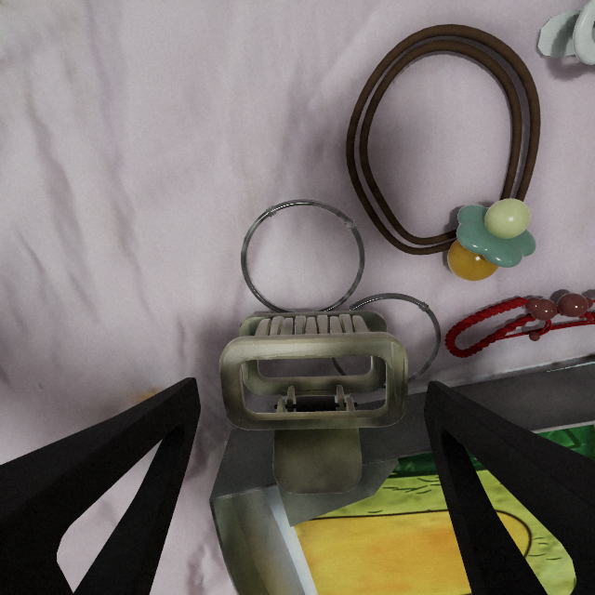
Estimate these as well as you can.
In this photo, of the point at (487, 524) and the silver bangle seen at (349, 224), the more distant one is the silver bangle seen at (349, 224).
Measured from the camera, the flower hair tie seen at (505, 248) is 10.1 centimeters away.
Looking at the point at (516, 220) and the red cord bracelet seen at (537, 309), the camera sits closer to the point at (516, 220).
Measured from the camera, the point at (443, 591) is 19.9 centimeters away.
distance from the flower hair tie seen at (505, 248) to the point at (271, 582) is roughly 18.9 centimeters
